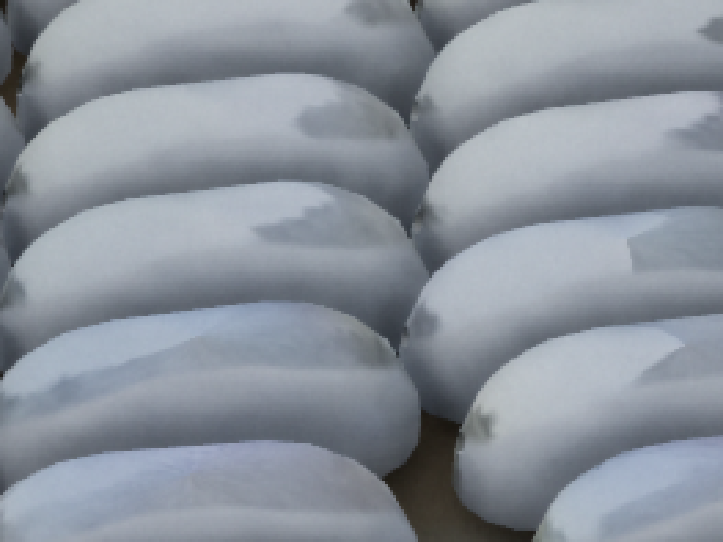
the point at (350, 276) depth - 107.4 centimetres
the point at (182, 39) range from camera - 111.0 centimetres
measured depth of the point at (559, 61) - 110.7 centimetres
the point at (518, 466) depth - 104.9 centimetres
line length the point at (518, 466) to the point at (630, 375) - 3.2 centimetres
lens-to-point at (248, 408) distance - 104.6 centimetres
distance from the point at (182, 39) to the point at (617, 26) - 9.9 centimetres
